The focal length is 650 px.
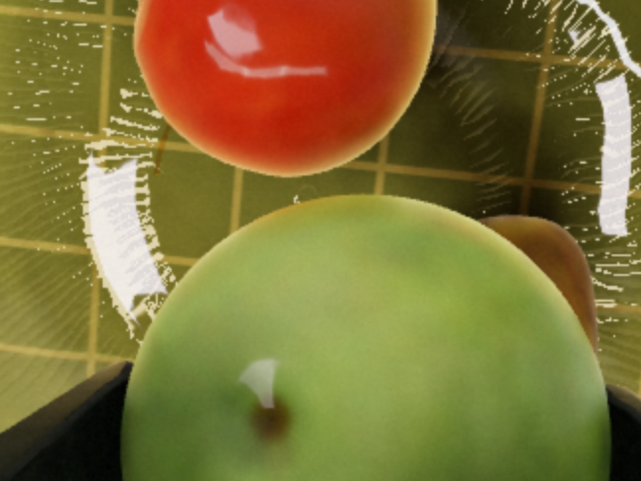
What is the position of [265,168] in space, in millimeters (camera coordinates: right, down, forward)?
(-14, -18, 159)

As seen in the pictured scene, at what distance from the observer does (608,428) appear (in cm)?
9.8

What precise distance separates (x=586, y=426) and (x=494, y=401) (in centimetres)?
2.0

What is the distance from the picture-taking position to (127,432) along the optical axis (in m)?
0.093

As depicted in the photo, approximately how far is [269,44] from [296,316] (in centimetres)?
6.8

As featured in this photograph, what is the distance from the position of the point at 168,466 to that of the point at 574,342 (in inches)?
2.35

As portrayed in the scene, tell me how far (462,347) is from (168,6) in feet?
0.317

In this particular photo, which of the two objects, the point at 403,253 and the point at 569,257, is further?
the point at 569,257

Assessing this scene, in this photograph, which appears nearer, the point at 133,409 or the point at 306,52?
the point at 133,409

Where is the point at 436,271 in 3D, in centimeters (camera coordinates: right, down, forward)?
(1.5, 0.4, 8.5)

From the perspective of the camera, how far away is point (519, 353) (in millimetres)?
83

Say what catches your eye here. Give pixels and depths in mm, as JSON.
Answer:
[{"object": "red fruit", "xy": [249, 54], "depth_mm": 131}]

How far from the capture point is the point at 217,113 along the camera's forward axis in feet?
0.464

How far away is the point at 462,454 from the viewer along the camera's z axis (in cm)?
7.5

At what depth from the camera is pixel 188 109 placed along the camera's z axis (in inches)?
5.71

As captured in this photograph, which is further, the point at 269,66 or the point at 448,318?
the point at 269,66

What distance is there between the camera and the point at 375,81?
13.8cm

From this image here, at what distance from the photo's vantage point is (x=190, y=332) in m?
0.089
